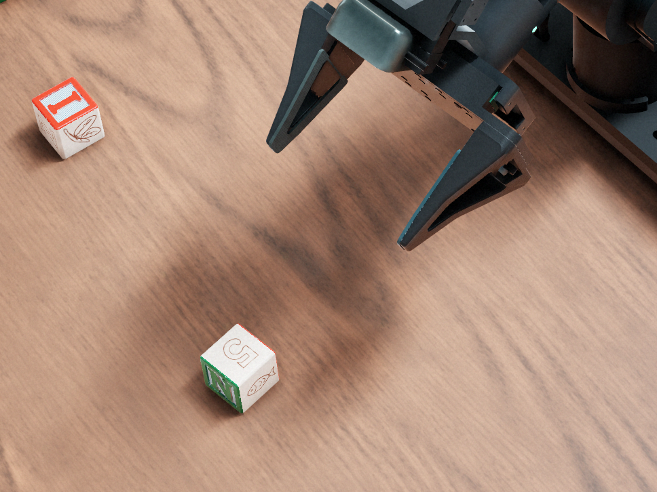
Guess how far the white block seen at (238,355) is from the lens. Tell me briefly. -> Maybe 4.2ft.
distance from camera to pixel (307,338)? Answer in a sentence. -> That's 4.3ft.
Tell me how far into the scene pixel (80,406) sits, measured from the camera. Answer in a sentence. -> It's about 4.3ft away.
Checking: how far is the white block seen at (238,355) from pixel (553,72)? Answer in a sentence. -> It's about 0.9ft.
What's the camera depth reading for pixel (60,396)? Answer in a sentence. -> It's about 4.3ft away.
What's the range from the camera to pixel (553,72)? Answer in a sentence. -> The depth is 4.5ft.
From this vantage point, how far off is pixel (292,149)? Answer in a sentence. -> I'd say 4.6ft.
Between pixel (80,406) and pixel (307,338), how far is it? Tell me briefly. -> About 0.4ft.
